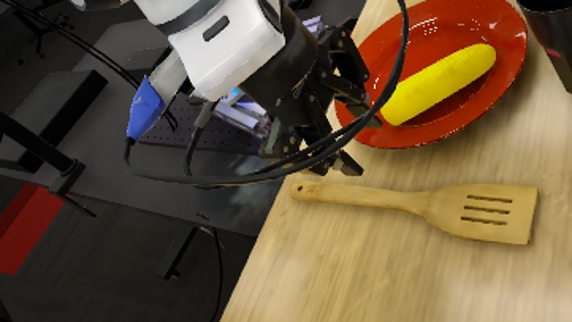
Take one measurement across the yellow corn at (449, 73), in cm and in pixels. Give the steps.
Real size ~ 14.7 cm
Opposite edges: (382, 114), (492, 48)
Size in the image = sqrt((492 - 382)**2 + (114 - 48)**2) = 128 px
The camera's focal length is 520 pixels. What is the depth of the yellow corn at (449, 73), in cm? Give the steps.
Depth = focal length * real size / size in the image = 520 * 14.7 / 128 = 59.7 cm
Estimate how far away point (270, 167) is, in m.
0.321
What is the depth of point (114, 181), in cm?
108.9
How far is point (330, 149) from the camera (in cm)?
31.0
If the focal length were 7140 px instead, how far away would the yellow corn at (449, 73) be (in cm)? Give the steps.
Depth = focal length * real size / size in the image = 7140 * 14.7 / 128 = 820.0 cm
